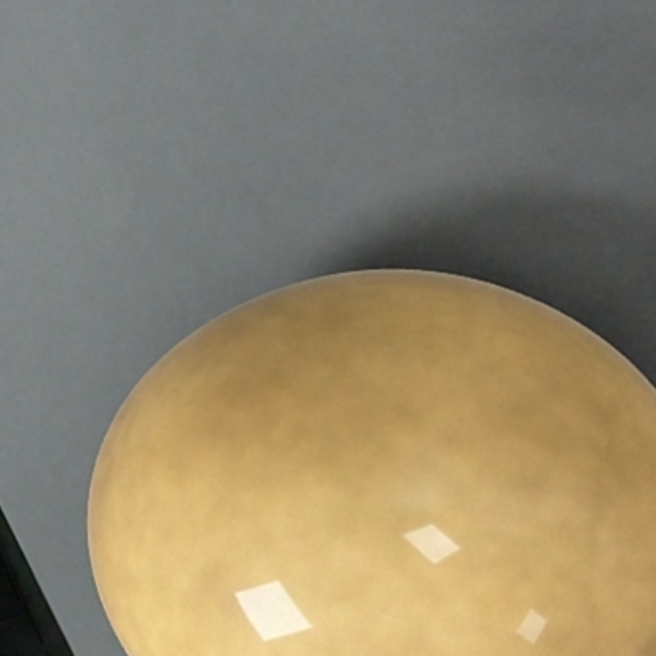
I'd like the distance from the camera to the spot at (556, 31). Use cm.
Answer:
The camera is 14.8 cm from the spot at (556, 31).
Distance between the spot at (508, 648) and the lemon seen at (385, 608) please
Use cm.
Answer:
It's about 1.3 cm.
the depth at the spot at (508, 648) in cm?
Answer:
12.7 cm.
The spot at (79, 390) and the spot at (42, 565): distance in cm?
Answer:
6.0 cm
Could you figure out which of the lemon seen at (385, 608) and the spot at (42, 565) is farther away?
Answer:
The spot at (42, 565) is deeper.
